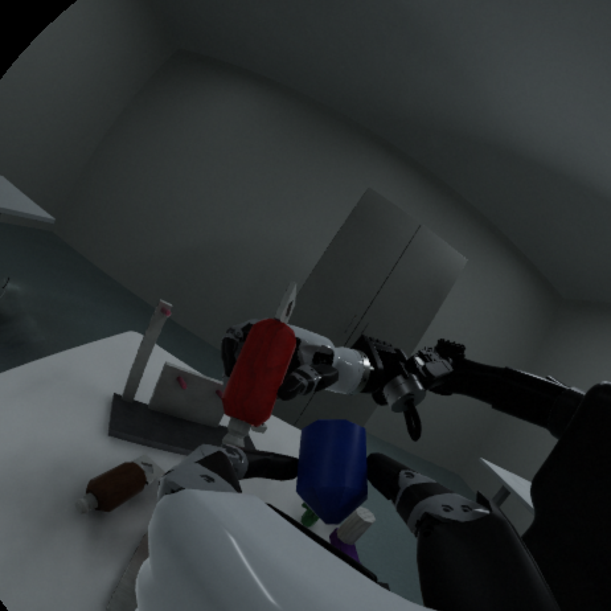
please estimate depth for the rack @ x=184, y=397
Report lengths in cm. Around 44.8 cm.
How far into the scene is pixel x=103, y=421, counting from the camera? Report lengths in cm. That's 34.4 cm.
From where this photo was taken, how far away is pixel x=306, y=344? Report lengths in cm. Roughly 29.1 cm from the viewpoint.
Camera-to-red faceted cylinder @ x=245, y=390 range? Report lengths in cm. Around 19.3 cm.
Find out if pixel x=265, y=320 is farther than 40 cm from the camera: No
